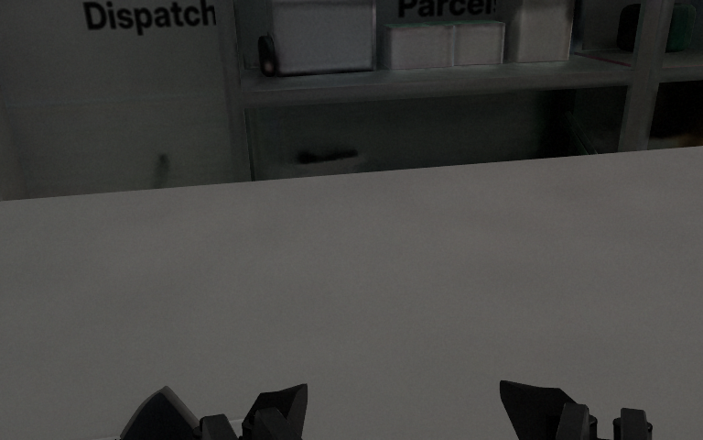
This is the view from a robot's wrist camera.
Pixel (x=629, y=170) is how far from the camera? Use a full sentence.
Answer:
Relative to the camera, pixel (x=629, y=170) sits at a depth of 919 millimeters.
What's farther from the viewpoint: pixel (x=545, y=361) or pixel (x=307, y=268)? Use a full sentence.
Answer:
Seen from the camera, of pixel (x=545, y=361) and pixel (x=307, y=268) the further one is pixel (x=307, y=268).
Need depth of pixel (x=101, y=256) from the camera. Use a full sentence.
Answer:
The z-distance from the camera to pixel (x=101, y=256) is 677 millimeters.
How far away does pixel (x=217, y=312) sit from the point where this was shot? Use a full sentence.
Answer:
Measured from the camera, pixel (x=217, y=312) is 555 millimeters away.
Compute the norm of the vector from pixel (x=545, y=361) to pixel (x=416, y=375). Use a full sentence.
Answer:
The direct distance between pixel (x=545, y=361) and pixel (x=416, y=375) works out to 109 millimeters.
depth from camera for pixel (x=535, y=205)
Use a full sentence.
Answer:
The z-distance from the camera to pixel (x=535, y=205) is 788 millimeters.
